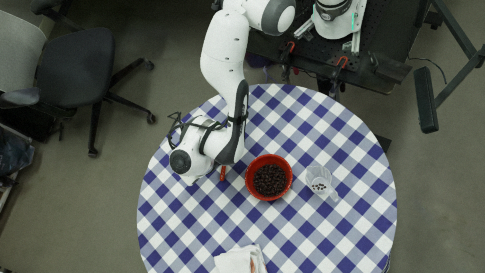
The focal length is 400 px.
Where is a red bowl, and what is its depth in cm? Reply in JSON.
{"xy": [248, 178], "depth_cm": 138.1}
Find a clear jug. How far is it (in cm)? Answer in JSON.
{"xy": [318, 177], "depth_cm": 136.5}
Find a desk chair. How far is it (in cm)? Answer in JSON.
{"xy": [72, 67], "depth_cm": 220.7}
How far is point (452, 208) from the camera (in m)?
1.906
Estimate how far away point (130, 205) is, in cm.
233.3
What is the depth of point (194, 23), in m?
2.749
